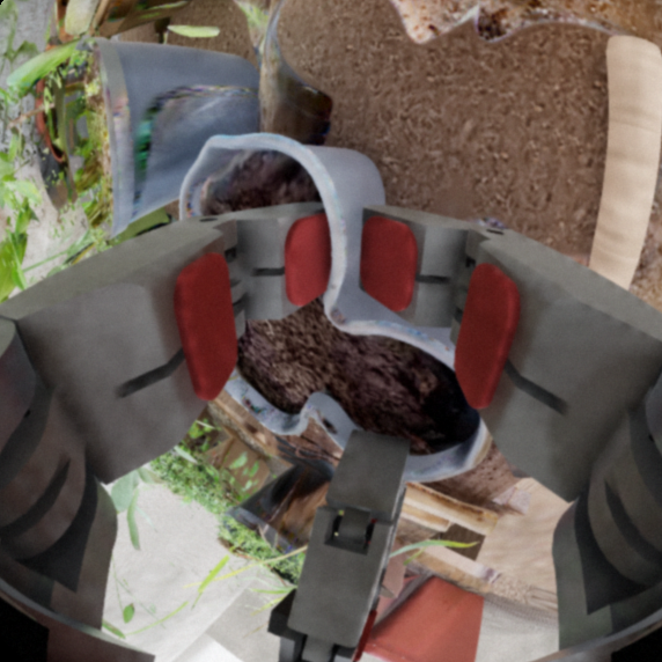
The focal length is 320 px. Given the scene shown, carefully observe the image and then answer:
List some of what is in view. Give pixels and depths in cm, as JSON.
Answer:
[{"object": "grey round pot", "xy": [126, 141], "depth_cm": 11.0}, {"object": "metal trowel", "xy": [639, 111], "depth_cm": 5.2}]

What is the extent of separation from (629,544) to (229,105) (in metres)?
0.232

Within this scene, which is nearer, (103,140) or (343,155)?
(343,155)

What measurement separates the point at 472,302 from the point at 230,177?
0.130m

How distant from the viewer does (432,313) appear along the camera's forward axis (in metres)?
0.102

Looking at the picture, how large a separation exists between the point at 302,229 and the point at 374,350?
0.228 feet

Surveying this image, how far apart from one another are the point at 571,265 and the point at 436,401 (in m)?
0.100

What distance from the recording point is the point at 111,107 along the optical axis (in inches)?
3.74

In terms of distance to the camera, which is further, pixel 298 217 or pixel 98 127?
pixel 98 127

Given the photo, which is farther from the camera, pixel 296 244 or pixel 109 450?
pixel 296 244

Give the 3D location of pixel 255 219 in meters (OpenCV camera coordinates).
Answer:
(-0.023, -0.033, 0.091)

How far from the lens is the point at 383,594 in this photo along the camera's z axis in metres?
0.370

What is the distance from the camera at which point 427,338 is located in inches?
4.41

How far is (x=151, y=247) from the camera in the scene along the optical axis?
5.9 cm

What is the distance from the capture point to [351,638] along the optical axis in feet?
0.343

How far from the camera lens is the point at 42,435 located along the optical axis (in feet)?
0.094

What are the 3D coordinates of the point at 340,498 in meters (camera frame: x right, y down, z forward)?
(0.004, 0.082, 0.143)

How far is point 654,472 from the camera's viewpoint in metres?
0.023
